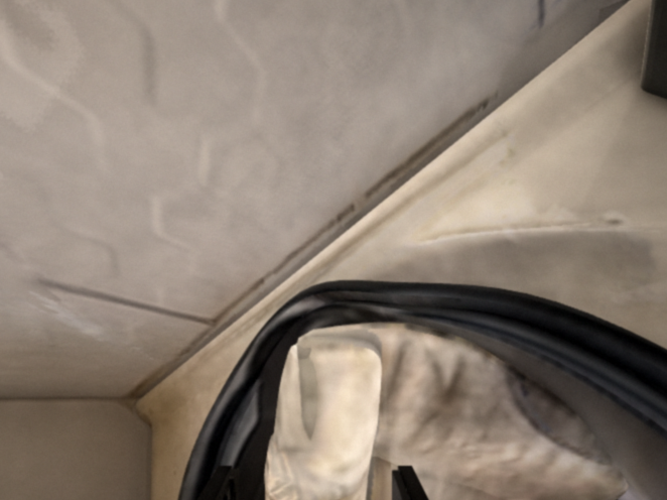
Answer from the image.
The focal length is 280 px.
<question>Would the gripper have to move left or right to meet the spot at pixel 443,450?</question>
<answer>Right</answer>
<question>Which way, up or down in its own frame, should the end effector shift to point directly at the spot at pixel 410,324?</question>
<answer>Up</answer>
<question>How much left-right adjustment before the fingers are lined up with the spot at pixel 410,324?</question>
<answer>Right by 4.7 centimetres</answer>
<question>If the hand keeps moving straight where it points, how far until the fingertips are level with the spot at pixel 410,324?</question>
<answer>1.0 centimetres</answer>
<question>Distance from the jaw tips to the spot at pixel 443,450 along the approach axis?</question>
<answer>2.9 centimetres</answer>
